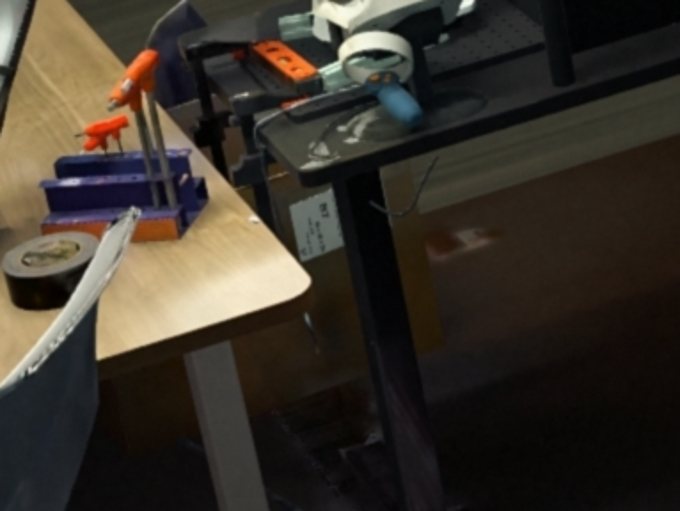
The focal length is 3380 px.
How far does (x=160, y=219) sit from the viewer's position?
4374 millimetres

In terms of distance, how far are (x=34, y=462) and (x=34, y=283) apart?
0.470 meters

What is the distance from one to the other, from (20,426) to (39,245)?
2.039 ft

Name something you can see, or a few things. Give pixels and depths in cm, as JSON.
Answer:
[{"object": "orange spirit level", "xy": [306, 77], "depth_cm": 446.2}, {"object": "office chair", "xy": [31, 456], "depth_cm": 380.6}]

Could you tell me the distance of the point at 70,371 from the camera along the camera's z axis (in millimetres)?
3896

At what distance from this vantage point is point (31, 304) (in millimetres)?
4264

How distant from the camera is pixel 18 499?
3.795m

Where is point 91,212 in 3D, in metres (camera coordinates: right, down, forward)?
(-0.326, -0.057, 4.434)

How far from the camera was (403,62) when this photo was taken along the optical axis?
4342 millimetres

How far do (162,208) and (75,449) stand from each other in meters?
0.532

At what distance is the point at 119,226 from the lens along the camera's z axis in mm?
3932

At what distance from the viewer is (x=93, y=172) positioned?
4.469 meters

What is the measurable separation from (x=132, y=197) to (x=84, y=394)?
49.8cm

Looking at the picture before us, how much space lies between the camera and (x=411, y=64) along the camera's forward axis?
430.2 centimetres

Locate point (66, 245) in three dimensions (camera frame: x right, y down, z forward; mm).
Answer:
(-350, -12, 4330)
